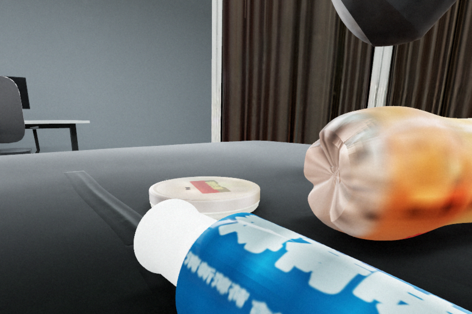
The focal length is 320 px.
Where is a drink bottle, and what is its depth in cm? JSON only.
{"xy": [361, 180], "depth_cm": 13.3}
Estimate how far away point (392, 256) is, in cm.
14.6
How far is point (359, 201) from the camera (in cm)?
13.9
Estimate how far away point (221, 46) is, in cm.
79.5
